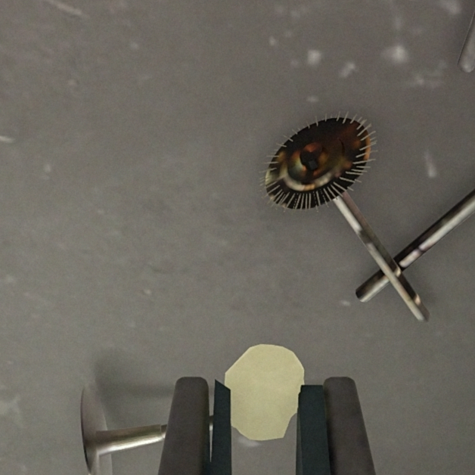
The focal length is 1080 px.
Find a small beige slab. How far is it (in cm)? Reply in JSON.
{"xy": [256, 417], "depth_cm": 13.0}
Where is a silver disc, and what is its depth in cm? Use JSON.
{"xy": [98, 464], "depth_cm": 19.0}
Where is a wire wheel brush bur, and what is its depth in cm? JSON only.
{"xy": [310, 170], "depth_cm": 15.3}
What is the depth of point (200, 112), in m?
0.163
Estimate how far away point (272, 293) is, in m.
0.183
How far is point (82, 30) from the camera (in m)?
0.157
